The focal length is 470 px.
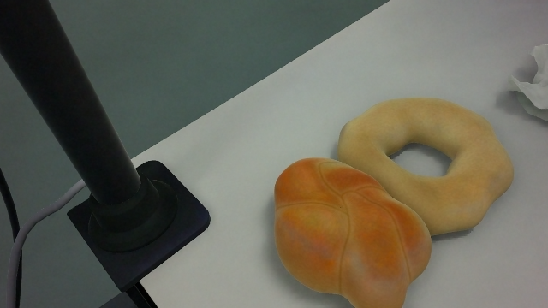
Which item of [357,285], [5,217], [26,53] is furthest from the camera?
[5,217]

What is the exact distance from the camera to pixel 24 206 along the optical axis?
1318 mm

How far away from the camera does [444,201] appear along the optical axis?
26.4cm

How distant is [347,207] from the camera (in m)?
0.248

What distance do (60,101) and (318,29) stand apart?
1.620 meters

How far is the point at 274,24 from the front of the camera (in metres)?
1.806

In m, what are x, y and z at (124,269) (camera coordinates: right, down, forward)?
(-0.088, 0.068, 0.276)

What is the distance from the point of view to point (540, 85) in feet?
1.082

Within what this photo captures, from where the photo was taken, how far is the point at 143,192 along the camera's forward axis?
0.279m

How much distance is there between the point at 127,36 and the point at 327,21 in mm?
787

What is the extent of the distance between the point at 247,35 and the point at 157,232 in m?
1.568

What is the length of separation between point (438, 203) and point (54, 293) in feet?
3.615

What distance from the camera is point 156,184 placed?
307mm

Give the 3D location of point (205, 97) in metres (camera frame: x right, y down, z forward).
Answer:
(-0.225, -0.185, 1.554)

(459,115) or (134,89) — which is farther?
(134,89)

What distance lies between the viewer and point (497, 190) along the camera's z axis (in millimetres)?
273

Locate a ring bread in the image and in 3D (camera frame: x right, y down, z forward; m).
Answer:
[452, 199], at (0.100, 0.026, 0.264)

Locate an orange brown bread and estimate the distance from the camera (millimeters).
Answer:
(325,198), 251 millimeters
